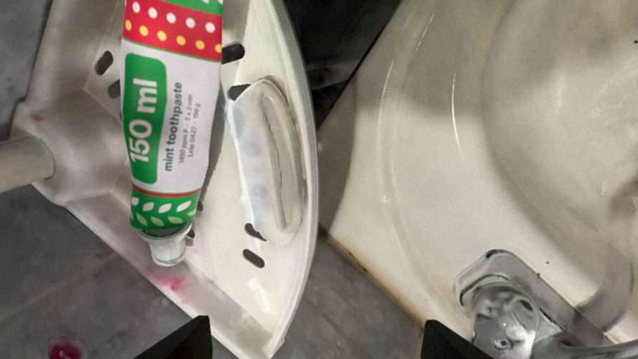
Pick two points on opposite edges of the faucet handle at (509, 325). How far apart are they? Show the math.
Actual size ≈ 4.4 cm
Opposite edges: (471, 325), (539, 325)
Size in the image = 539 - 471 = 68 px
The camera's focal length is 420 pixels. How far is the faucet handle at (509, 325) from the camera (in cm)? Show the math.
Distance = focal length · actual size / size in the image = 420 · 4.4 / 68 = 27.2 cm
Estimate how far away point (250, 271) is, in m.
0.252
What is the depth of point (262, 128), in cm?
20.3
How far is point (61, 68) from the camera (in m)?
0.229
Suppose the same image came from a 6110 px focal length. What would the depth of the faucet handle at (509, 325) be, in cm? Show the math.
Distance = focal length · actual size / size in the image = 6110 · 4.4 / 68 = 395.4 cm
